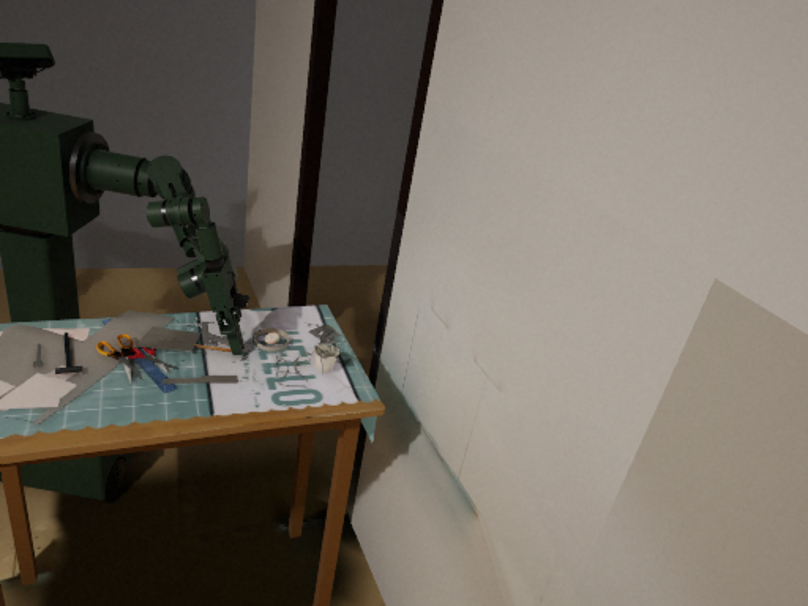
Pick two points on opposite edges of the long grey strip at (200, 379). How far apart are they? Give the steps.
Physical span ≈ 15.9 cm
Edges: (162, 380), (238, 379)
Span in pixels = √((238 − 162)² + (380 − 379)²) = 76 px
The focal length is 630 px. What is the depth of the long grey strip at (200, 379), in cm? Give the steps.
Distance = focal length × physical span / span in pixels = 630 × 15.9 / 76 = 131.8 cm
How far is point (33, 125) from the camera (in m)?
1.640
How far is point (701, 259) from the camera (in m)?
0.818
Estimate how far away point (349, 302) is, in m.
3.492
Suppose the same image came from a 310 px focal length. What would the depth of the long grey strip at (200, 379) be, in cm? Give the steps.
Distance = focal length × physical span / span in pixels = 310 × 15.9 / 76 = 64.9 cm
